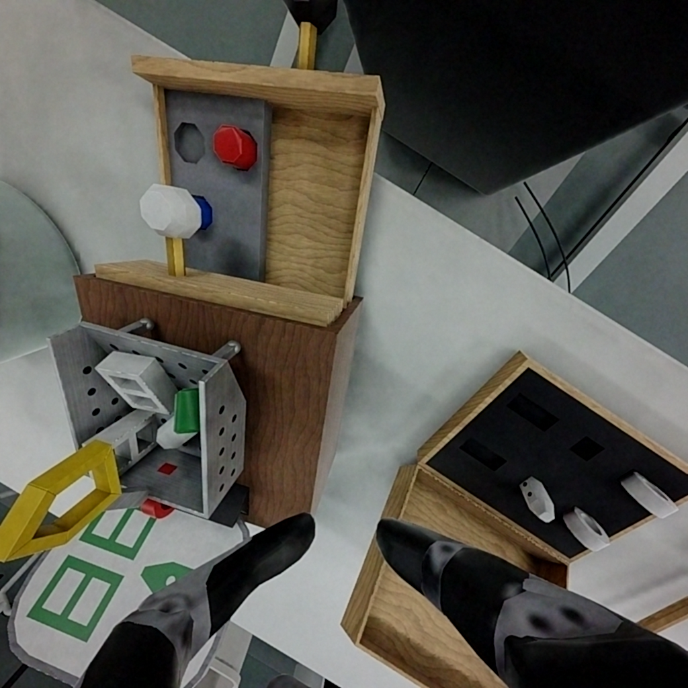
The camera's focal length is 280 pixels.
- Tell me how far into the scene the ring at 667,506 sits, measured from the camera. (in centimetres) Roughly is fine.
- Roughly 18 centimetres.
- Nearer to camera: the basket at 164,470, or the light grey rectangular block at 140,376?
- The closer one is the light grey rectangular block.
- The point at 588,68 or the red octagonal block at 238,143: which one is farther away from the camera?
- That would be the point at 588,68.
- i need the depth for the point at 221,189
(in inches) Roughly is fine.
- Depth: 7 inches.
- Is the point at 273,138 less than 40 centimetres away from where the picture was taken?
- Yes.
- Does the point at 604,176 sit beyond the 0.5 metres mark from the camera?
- Yes.
